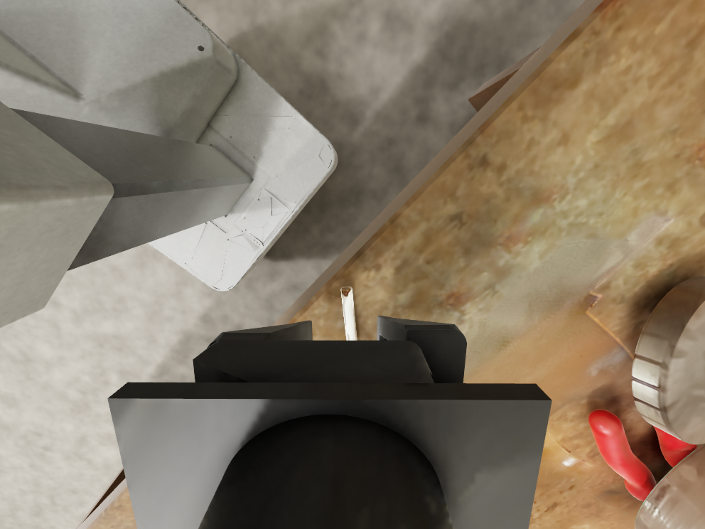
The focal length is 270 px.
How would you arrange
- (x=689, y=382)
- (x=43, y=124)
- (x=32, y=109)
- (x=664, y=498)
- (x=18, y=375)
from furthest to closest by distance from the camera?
1. (x=18, y=375)
2. (x=32, y=109)
3. (x=43, y=124)
4. (x=664, y=498)
5. (x=689, y=382)

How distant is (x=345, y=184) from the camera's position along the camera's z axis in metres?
0.913

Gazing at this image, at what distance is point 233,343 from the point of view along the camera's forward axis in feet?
0.293

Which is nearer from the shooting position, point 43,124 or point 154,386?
point 154,386

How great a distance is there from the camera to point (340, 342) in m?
0.089

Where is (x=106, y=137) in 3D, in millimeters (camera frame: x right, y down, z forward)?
(-300, -155, 335)

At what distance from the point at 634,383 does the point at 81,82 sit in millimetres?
717

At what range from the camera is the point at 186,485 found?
0.070 m

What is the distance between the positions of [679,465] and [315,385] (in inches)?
12.16

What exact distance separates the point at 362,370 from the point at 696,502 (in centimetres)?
29.5

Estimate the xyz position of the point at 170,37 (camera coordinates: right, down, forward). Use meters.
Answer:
(-0.308, -0.385, 0.462)

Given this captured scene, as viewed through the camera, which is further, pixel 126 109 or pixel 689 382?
pixel 126 109

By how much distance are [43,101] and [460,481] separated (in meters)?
0.613

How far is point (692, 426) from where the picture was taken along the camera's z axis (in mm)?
171

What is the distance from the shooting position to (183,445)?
6.7cm

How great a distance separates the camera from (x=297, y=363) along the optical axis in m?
0.083

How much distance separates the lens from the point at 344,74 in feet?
2.664

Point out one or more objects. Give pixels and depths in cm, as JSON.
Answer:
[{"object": "slim white stick", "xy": [350, 308], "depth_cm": 18.4}, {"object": "red handled pliers", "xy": [635, 485], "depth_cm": 22.5}]
